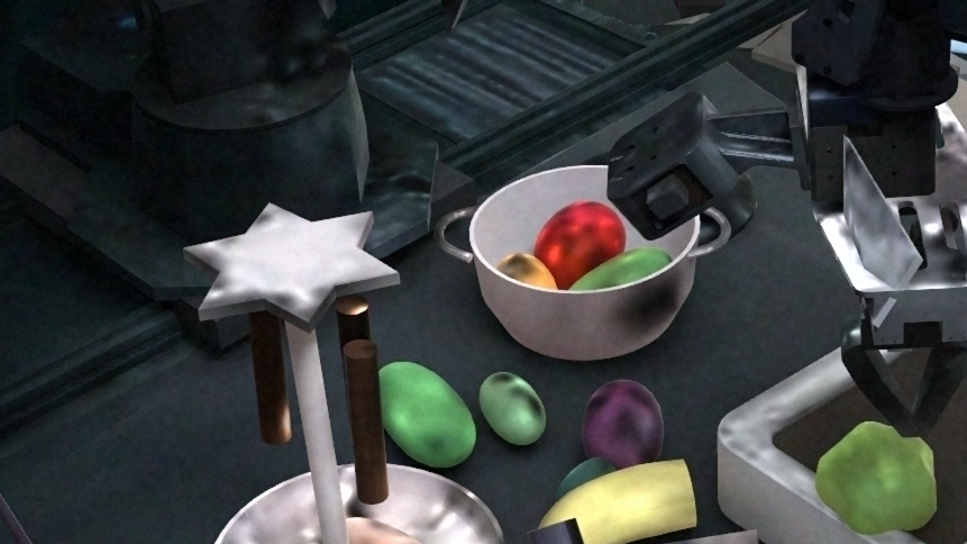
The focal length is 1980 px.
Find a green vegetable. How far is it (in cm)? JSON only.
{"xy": [452, 435], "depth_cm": 96.7}
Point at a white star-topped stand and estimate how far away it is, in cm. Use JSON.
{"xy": [293, 253], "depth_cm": 81.0}
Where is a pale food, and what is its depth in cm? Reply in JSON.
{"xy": [365, 532], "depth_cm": 92.4}
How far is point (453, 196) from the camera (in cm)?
113.1
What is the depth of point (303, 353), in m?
0.829
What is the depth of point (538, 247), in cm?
107.2
